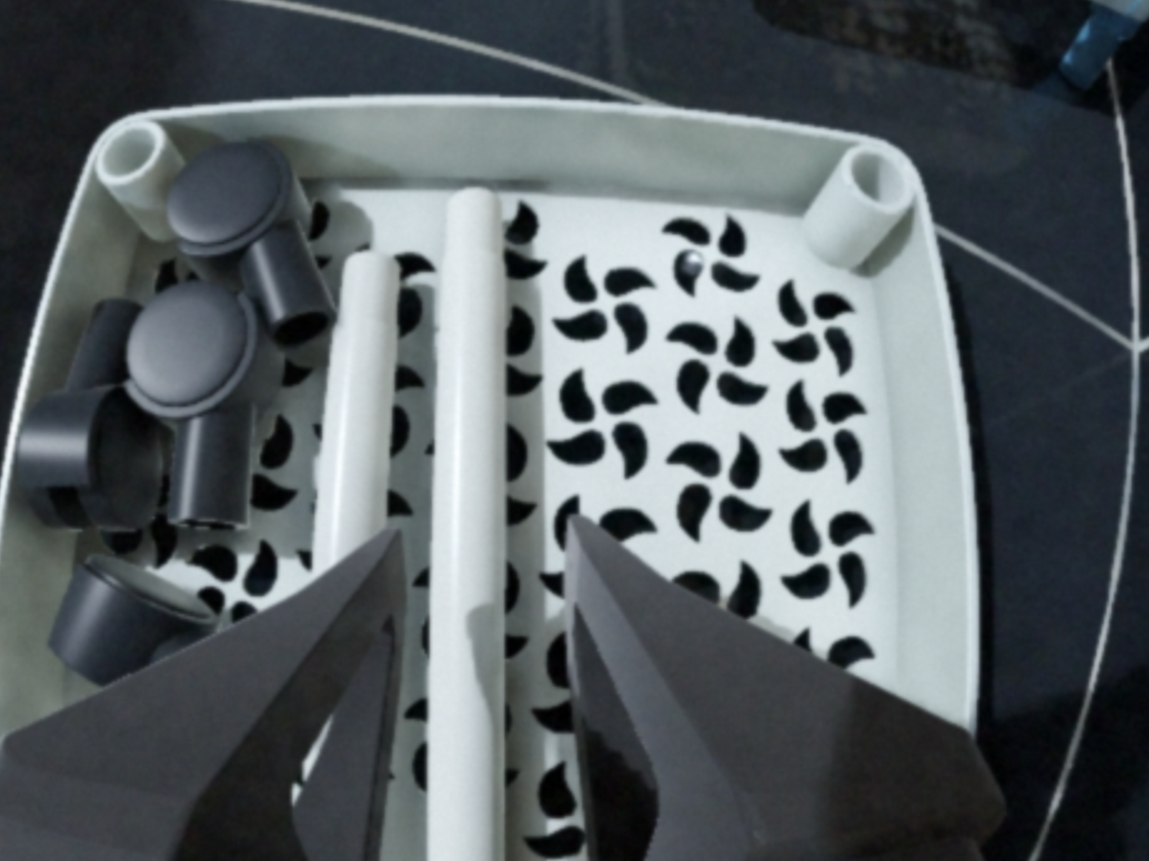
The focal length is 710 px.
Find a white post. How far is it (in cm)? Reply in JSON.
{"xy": [455, 849], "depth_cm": 11.6}
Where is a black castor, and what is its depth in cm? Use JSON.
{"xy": [83, 477], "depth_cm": 12.1}
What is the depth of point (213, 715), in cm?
4.8
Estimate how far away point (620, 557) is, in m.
0.084
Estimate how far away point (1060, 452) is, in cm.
15.9
